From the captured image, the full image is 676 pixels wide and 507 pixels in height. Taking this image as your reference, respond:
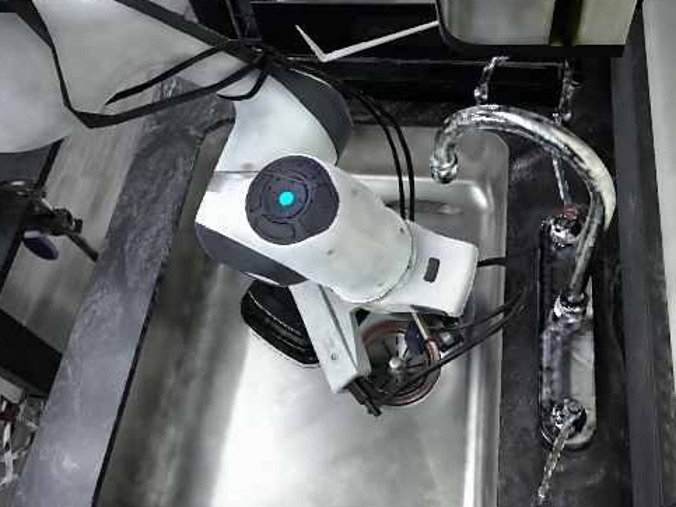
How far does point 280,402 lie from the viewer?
2.845 feet

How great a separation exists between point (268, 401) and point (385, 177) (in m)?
0.354

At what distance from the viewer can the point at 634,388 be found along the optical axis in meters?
0.636

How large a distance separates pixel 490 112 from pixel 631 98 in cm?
30.9

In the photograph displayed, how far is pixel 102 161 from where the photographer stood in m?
2.075

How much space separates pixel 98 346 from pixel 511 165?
1.698 feet

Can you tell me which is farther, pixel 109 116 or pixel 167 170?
pixel 167 170

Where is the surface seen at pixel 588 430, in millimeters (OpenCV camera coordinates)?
(232, 164, 635)

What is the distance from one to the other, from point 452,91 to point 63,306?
1.365 meters

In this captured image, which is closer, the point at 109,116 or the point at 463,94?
the point at 109,116

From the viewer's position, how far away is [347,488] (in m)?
0.804

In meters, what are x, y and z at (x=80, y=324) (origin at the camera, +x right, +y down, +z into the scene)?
(-0.294, 0.081, 0.796)

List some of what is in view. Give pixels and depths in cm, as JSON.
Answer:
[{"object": "steel knife", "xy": [437, 206], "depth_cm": 96.7}, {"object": "tap lever handle", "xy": [570, 411], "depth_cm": 60.3}, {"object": "tap gooseneck spout", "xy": [594, 171], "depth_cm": 47.5}]

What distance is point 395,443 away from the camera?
82.2 cm

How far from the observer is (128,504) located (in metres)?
0.785

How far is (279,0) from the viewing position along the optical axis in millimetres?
782

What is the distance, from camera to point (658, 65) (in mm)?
682

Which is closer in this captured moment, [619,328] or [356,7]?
[619,328]
